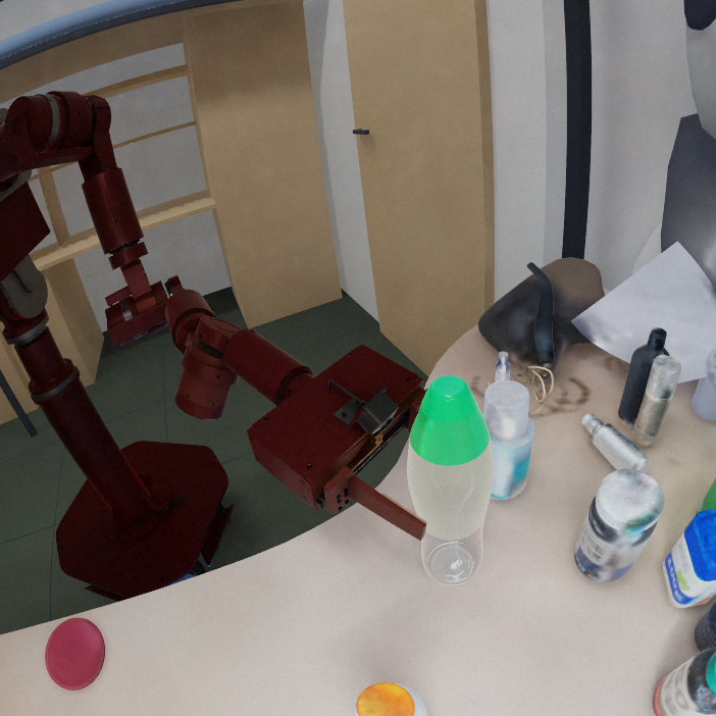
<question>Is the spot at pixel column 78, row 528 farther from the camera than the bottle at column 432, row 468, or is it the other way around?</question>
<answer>spot at pixel column 78, row 528</answer>
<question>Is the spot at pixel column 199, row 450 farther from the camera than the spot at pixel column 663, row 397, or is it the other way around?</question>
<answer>spot at pixel column 199, row 450</answer>
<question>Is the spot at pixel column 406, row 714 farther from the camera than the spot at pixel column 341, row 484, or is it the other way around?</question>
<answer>spot at pixel column 341, row 484</answer>
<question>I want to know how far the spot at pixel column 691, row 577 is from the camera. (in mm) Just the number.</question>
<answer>258</answer>
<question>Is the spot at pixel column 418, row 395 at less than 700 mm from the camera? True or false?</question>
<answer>true</answer>
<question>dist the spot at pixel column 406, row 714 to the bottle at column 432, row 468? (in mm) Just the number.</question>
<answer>161</answer>
